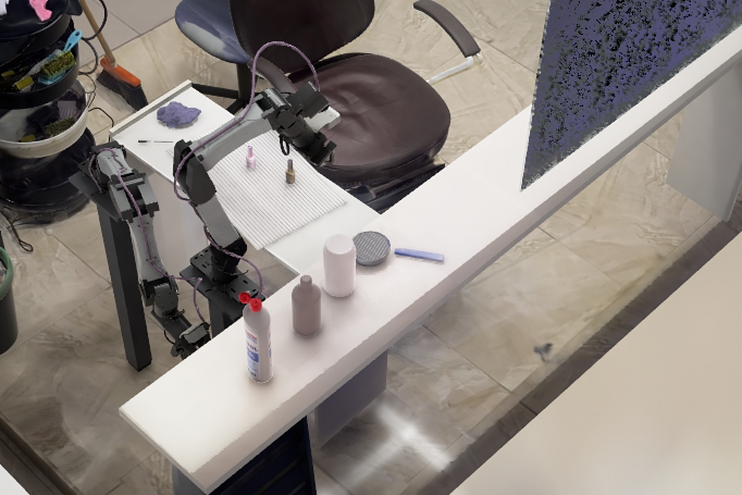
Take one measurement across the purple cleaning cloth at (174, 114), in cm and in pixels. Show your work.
Real size ≈ 10.6 cm
Edge pixels: (158, 109), (192, 121)
Size in pixels = √((192 − 158)² + (121 − 109)²) = 36 px
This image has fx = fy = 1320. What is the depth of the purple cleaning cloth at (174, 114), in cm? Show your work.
Distance = focal length × real size / size in pixels = 1320 × 10.6 / 36 = 388.7 cm
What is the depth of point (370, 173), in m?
3.789
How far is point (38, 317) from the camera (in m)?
4.189
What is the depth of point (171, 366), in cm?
408.7
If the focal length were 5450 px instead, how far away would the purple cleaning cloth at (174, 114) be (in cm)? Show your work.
Distance = focal length × real size / size in pixels = 5450 × 10.6 / 36 = 1604.7 cm
